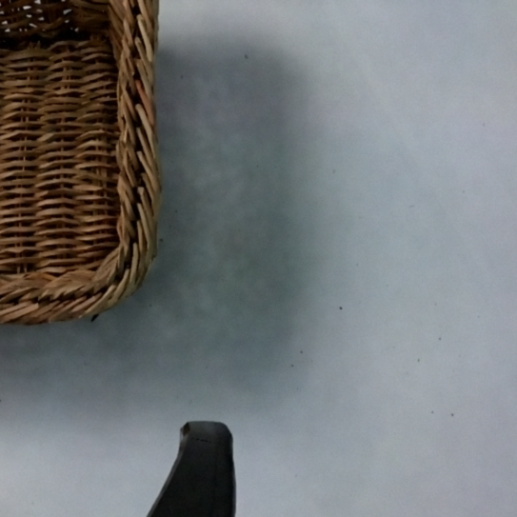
For a straight-on approach to the brown wicker basket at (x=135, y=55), shift the end effector 63 millimetres to the left and 32 millimetres up.
The gap from the gripper tips to the spot at (x=420, y=318) is around 287 millimetres.
The gap from the gripper tips to the spot at (x=394, y=191) is around 306 millimetres.
